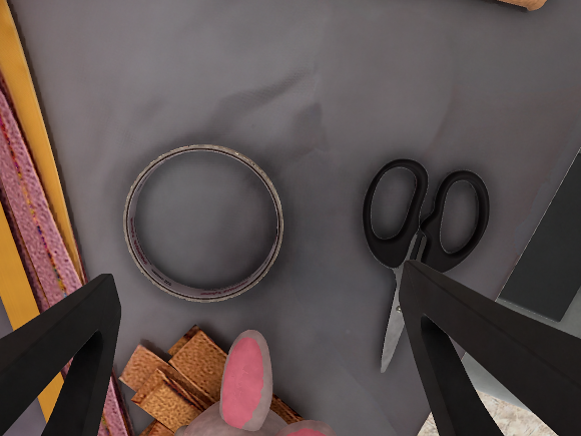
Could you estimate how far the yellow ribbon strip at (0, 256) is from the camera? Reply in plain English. Looks like 0.218 m.
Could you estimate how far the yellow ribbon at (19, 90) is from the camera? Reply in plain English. Looks like 0.208 m.
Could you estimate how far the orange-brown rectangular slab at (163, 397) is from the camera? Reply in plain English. Looks like 0.226 m.
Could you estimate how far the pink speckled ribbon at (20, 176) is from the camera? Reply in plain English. Looks like 0.212 m.
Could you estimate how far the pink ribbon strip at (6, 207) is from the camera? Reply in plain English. Looks like 0.218 m.
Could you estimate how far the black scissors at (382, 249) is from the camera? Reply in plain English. Looks like 0.213 m.
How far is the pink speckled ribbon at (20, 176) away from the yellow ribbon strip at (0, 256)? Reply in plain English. 0.044 m or so.
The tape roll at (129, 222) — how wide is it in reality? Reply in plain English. The tape roll at (129, 222): about 0.081 m.
